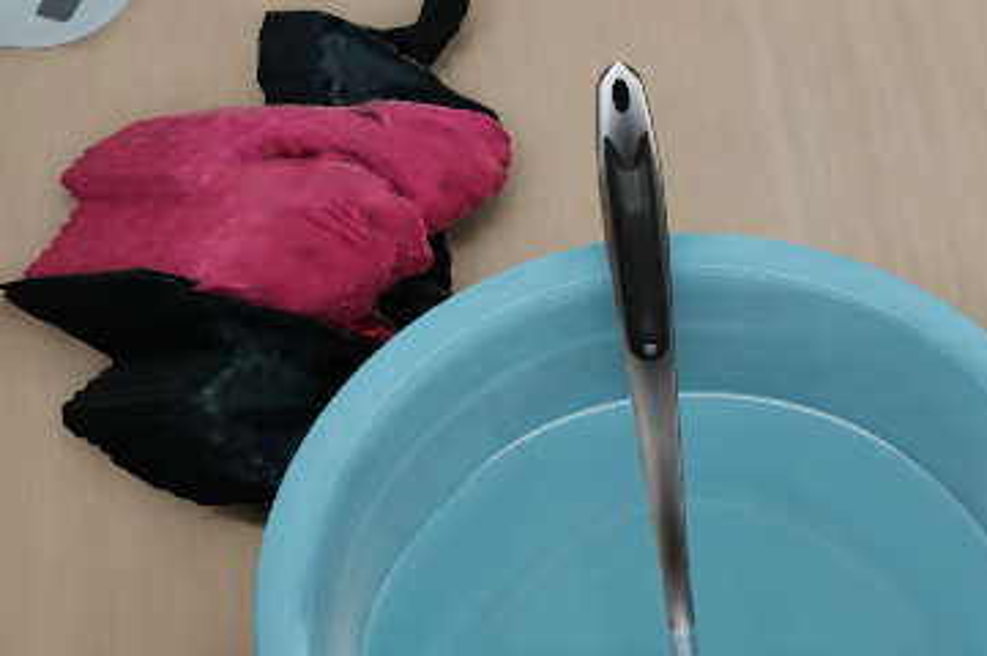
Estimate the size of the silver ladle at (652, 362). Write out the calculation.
Actual span ≈ 18.1 cm
Edge pixels: (615, 63), (686, 630)
Apparent span = √((686 - 615)² + (630 - 63)²) = 571 px
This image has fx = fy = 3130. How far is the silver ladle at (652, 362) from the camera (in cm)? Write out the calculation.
Distance = focal length · actual span / apparent span = 3130 · 18.1 / 571 = 99.2 cm
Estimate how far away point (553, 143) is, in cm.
115.4
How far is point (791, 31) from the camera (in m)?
1.187
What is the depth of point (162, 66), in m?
1.179
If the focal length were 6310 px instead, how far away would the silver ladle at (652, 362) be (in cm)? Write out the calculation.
Distance = focal length · actual span / apparent span = 6310 · 18.1 / 571 = 200.0 cm
